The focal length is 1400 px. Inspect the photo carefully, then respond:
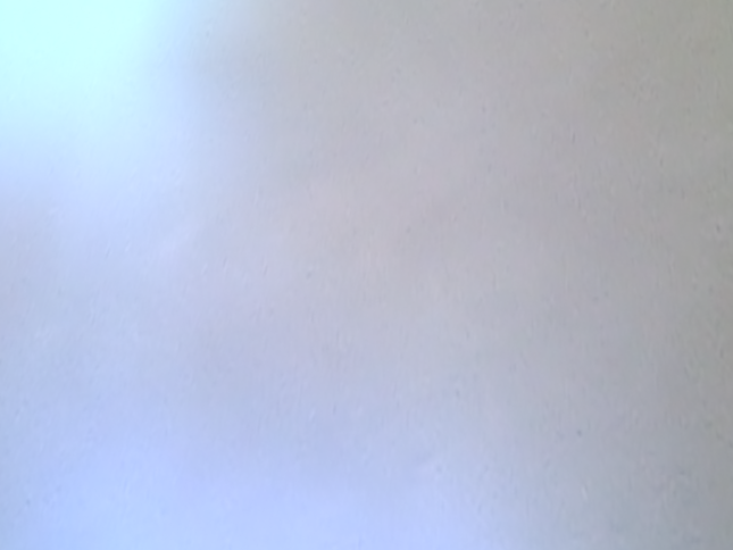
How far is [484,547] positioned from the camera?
1.419 ft

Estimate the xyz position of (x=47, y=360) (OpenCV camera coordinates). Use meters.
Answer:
(-0.115, 0.031, 0.504)

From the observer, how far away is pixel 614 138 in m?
0.546

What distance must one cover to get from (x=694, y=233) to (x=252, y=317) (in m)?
0.161

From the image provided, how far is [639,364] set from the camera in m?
0.472

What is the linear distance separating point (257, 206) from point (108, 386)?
97mm

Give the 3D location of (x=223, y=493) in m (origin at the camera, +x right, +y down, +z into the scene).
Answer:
(-0.047, 0.071, 0.457)

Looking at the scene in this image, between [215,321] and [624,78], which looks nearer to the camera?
[215,321]

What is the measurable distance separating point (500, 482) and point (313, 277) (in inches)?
4.42

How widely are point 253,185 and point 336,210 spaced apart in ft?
0.124

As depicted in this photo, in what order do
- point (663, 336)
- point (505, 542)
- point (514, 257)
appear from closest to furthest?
1. point (505, 542)
2. point (663, 336)
3. point (514, 257)

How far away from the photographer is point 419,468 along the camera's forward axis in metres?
0.454

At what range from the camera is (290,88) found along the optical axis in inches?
23.22

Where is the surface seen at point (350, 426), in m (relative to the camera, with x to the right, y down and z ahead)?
(-0.005, 0.050, 0.469)

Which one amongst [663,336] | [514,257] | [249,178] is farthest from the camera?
[249,178]

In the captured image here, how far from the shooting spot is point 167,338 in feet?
1.655

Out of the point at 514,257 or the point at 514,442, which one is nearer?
the point at 514,442

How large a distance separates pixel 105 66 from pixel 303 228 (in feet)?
0.474

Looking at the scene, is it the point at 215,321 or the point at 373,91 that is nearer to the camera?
the point at 215,321

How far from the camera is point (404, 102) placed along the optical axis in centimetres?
57.5

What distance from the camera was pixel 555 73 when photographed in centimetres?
57.5

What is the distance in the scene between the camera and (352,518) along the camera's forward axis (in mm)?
445
